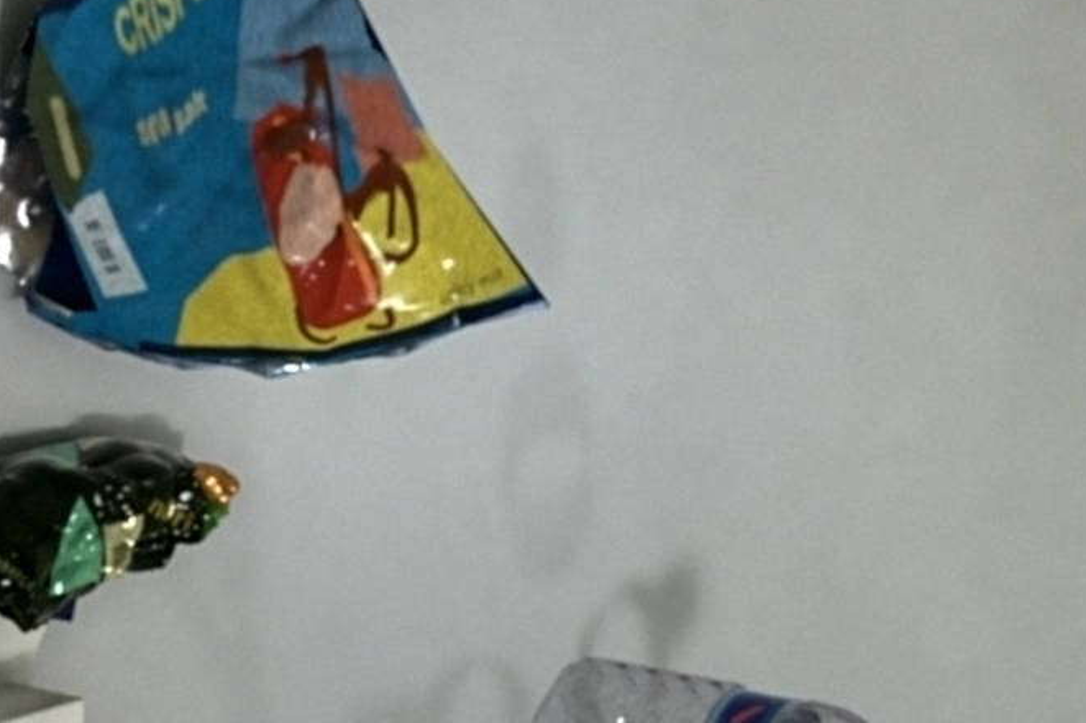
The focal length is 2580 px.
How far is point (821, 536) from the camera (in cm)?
112.2
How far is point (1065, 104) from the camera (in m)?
1.326
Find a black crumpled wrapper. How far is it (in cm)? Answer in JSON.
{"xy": [48, 559], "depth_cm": 69.5}
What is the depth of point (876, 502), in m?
1.164
